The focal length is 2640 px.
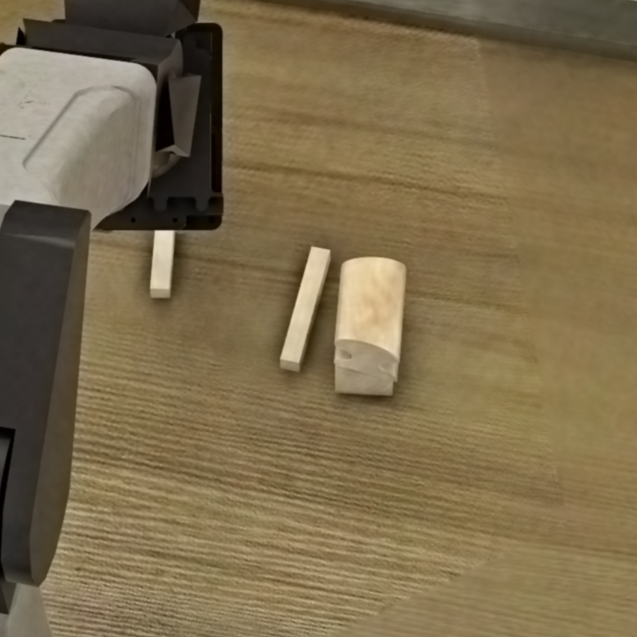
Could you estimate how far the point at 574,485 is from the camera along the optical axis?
1.32 meters

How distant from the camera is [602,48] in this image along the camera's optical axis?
4.796 feet

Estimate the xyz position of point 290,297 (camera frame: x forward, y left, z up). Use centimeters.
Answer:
(137.3, 1.5, 1.1)

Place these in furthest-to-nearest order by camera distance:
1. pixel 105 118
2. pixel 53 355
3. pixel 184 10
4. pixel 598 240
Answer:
pixel 598 240, pixel 184 10, pixel 105 118, pixel 53 355

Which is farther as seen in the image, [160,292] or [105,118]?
[160,292]

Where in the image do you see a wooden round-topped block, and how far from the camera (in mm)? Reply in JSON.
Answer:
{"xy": [372, 324], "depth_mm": 1297}

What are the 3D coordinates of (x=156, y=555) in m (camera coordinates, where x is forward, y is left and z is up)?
(1.301, 0.080, -0.117)

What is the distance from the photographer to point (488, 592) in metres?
1.29

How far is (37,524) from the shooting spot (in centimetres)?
86.6

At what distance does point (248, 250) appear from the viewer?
1.39 metres

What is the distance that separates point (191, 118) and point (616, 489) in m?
0.33

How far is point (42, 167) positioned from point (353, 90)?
52.8 cm

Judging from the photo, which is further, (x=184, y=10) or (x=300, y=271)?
(x=300, y=271)

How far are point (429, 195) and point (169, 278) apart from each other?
14.8 cm

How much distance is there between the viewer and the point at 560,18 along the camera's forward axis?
146.1 cm

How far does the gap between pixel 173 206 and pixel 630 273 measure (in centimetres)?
26.6

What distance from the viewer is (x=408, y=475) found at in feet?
4.34

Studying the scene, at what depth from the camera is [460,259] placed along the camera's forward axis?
4.541 feet
